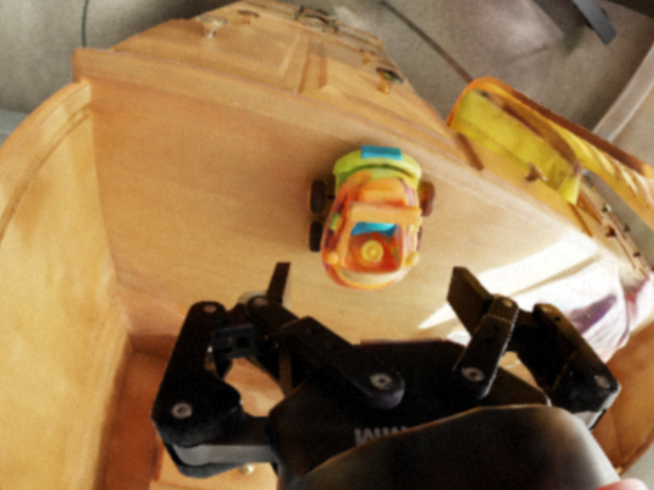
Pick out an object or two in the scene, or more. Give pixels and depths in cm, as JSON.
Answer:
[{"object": "orange toy car", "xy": [372, 248], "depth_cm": 23.5}]

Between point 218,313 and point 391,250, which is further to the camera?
point 391,250

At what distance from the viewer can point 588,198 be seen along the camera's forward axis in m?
0.596

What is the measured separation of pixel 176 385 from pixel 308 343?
3.9 cm

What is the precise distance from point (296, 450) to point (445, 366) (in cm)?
5.1

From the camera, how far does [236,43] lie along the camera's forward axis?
25.3 centimetres

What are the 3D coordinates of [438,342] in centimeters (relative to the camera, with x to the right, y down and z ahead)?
(3.7, 3.2, 9.9)

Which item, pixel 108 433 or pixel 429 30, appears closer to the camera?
pixel 108 433

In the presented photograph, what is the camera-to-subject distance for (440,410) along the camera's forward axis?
0.234 ft

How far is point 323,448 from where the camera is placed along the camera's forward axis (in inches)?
2.41

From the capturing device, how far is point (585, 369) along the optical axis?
7.6 cm

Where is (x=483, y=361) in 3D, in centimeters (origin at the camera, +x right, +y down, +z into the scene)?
(4.5, 3.3, 8.0)

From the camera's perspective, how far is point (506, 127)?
431mm

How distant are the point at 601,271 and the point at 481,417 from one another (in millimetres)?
425

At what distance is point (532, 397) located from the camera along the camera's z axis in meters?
0.072

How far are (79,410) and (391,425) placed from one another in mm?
381

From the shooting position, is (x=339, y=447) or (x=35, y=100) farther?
(x=35, y=100)

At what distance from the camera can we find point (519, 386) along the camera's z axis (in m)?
0.077
